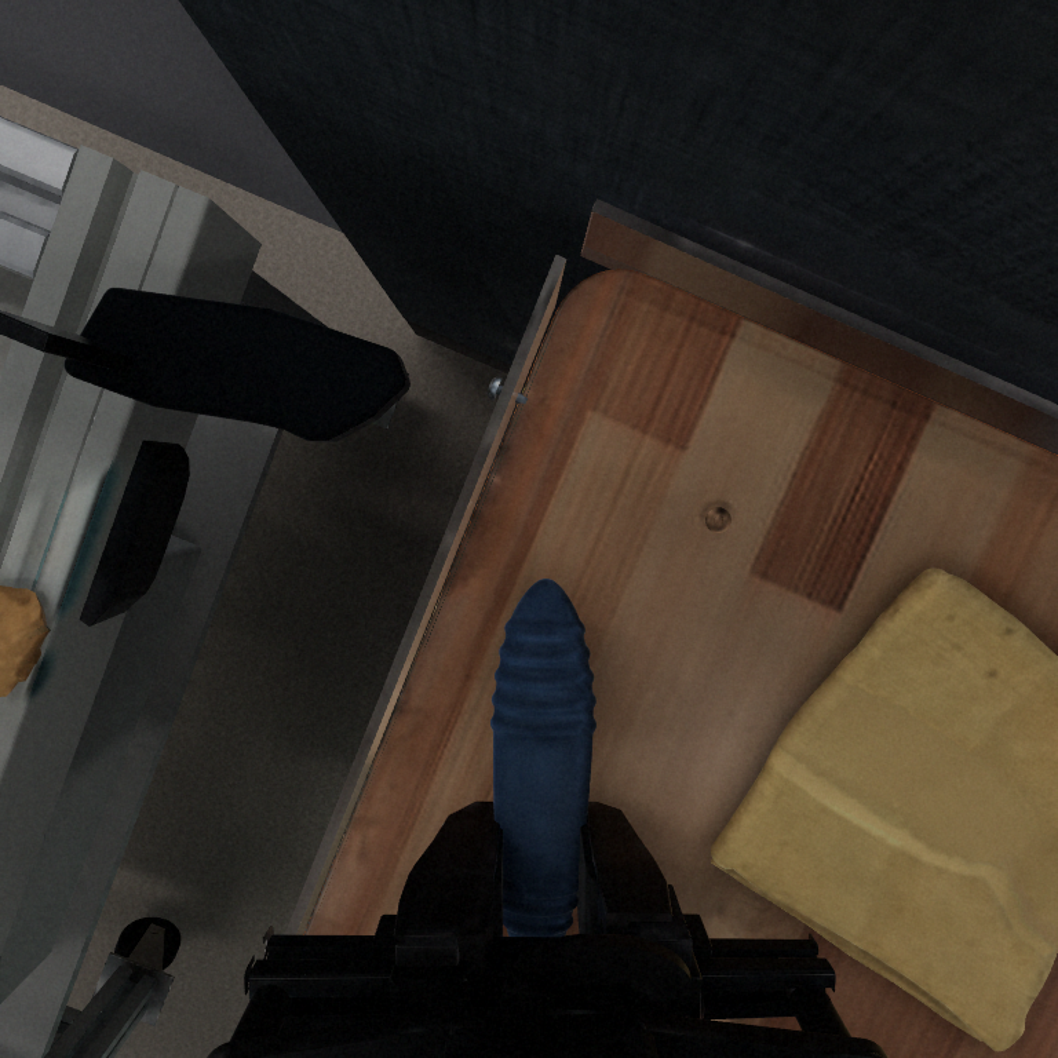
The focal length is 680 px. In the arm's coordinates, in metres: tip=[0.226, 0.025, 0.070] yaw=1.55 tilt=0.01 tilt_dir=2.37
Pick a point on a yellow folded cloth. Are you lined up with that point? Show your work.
Yellow folded cloth: pixel (958, 825)
Spot straight below the gripper: (537, 773)
Offset right in the picture: about 0.118 m
Offset up in the picture: about -0.012 m
Picture right, in the arm's axes = (cos(yaw), sin(yaw)) = (cos(1.55), sin(1.55)) = (0.021, 1.000)
Picture up, in the arm's axes = (-sin(yaw), cos(yaw)) = (-1.000, 0.021)
Move = offset right * picture right + offset up * picture up = 0.118 * (0.021, 1.000) + (-0.012) * (-1.000, 0.021) = (0.014, 0.118) m
Goal = tip + move = (0.226, 0.025) + (0.014, 0.118) = (0.240, 0.143) m
Distance to move = sqrt(0.014^2 + 0.118^2) = 0.119 m
Lined up (within 0.02 m)? 0.119 >= 0.02, so no
